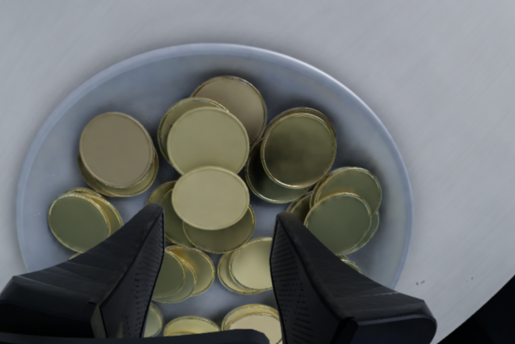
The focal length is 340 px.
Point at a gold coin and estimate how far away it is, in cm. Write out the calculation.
Position in the image: (199, 189)
Edge pixels: (171, 197), (249, 197)
Span in the image = 249 - 171 = 78 px
Real span ≈ 3.3 cm
Distance from the camera = focal length * real span / span in the image = 340 * 3.3 / 78 = 14.4 cm
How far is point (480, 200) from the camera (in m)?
0.163
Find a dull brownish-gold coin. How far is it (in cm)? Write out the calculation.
Position in the image: (124, 158)
Edge pixels: (88, 122), (143, 176)
Span in the image = sqrt((143 - 88)^2 + (176 - 122)^2) = 77 px
Real span ≈ 3.4 cm
Distance from the camera = focal length * real span / span in the image = 340 * 3.4 / 77 = 15.0 cm
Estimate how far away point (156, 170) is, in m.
0.149
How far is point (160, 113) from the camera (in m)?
0.148
